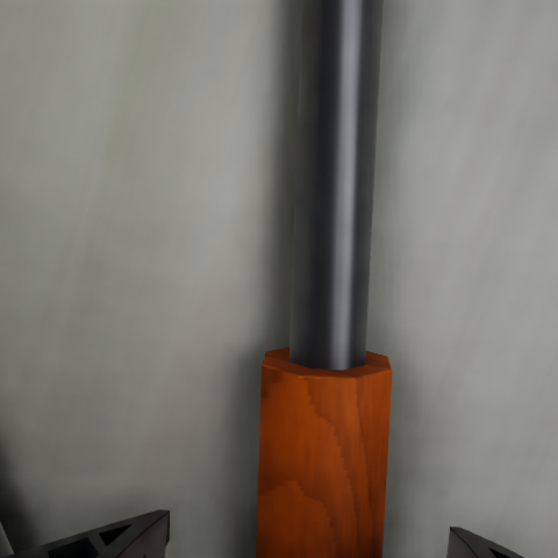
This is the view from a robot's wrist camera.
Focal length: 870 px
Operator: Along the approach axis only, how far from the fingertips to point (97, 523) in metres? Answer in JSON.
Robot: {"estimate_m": 0.014}
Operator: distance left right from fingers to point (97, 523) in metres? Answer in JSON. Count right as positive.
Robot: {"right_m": -0.033}
